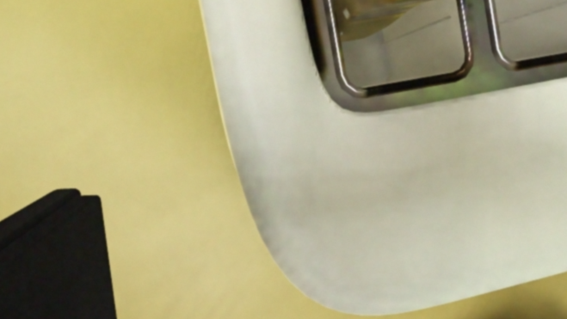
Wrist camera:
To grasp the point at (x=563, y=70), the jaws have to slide right.
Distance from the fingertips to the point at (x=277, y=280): 22.4 cm.
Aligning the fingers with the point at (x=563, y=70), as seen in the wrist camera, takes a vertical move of 2.0 cm up.
